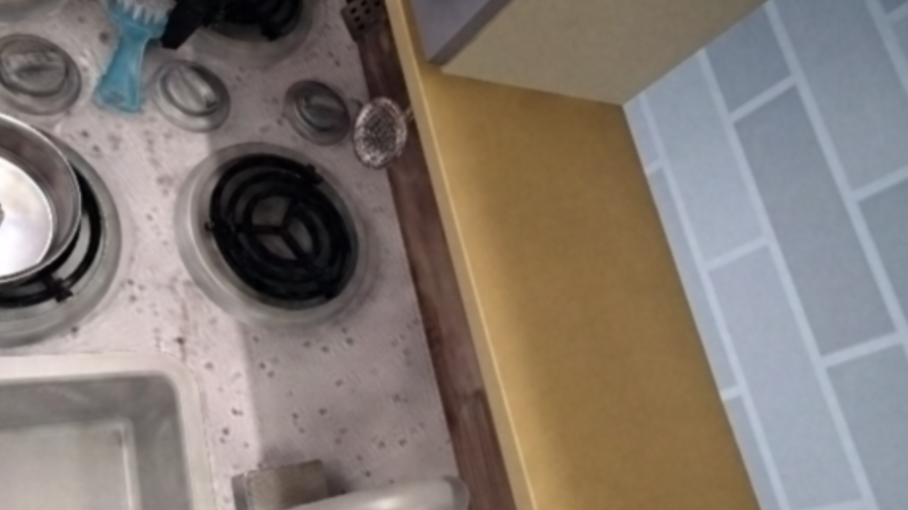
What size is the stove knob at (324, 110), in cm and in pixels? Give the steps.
Actual size: about 3.6 cm
Edges: (297, 97), (342, 119)
Apparent size = sqrt((342 - 297)^2 + (119 - 97)^2) = 50 px
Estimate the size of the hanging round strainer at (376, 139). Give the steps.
Actual size: about 4.8 cm
Edges: (366, 167), (391, 99)
Apparent size = sqrt((391 - 366)^2 + (167 - 99)^2) = 72 px
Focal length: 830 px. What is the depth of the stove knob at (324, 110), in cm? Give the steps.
Distance from the camera = focal length * actual size / apparent size = 830 * 3.6 / 50 = 59.8 cm
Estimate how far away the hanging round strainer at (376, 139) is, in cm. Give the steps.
Distance from the camera = focal length * actual size / apparent size = 830 * 4.8 / 72 = 55.3 cm
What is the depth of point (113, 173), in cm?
50.1
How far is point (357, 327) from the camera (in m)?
0.564
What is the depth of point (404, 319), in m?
0.591
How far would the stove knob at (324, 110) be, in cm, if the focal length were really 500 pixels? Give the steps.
Distance from the camera = focal length * actual size / apparent size = 500 * 3.6 / 50 = 36.0 cm
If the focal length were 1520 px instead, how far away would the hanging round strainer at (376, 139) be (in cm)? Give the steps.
Distance from the camera = focal length * actual size / apparent size = 1520 * 4.8 / 72 = 101.3 cm
